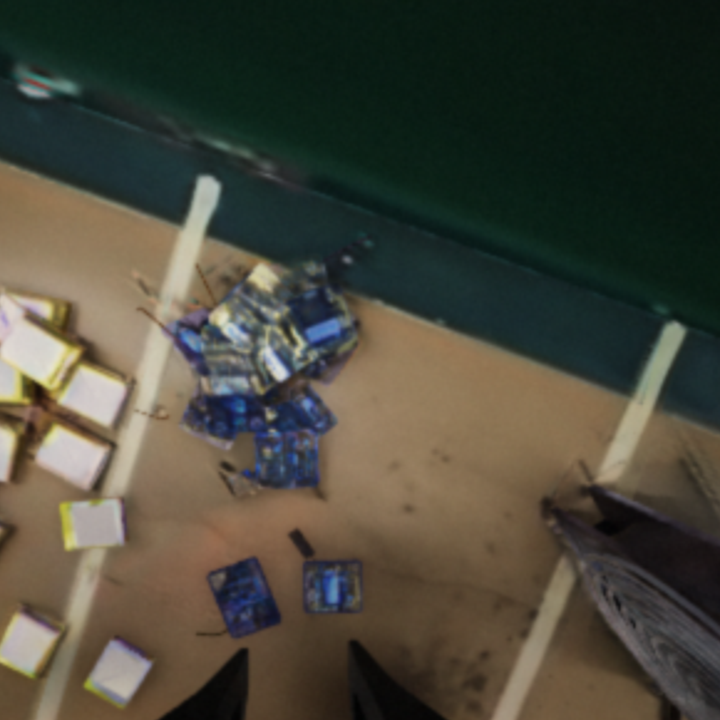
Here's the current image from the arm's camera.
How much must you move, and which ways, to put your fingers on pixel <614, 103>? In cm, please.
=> right by 15.8, then up by 23.4, then forward by 7.9
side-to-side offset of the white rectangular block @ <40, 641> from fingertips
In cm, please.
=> left by 14.1
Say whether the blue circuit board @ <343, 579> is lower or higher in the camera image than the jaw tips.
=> higher
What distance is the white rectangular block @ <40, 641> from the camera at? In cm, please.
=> 20.7
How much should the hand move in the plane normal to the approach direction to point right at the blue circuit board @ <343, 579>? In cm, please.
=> right by 2.3, then down by 1.4
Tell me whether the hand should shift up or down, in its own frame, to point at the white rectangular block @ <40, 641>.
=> down
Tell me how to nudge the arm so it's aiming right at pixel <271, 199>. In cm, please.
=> left by 1.5, then up by 18.6
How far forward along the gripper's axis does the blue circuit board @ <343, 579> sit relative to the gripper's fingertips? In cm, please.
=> 7.4
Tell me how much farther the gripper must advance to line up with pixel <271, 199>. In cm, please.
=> 7.8
